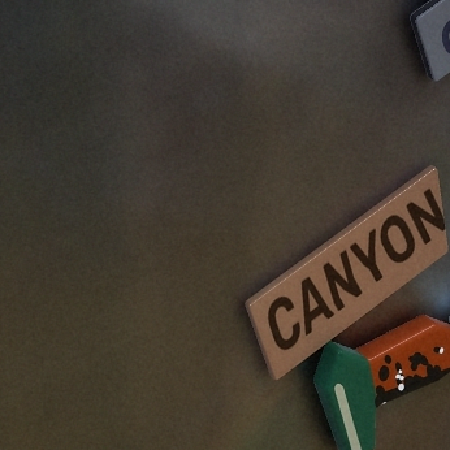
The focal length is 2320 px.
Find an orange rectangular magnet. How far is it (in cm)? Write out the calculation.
Location: (363, 281)
Endpoints: (258, 342), (442, 205)
Span in pixels = √((442 - 258)² + (342 - 205)²) = 229 px
Physical span ≈ 8.4 cm
Depth = focal length × physical span / span in pixels = 2320 × 8.4 / 229 = 85.1 cm
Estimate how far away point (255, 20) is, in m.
0.72
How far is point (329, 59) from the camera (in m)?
0.75
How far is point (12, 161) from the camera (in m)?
0.69
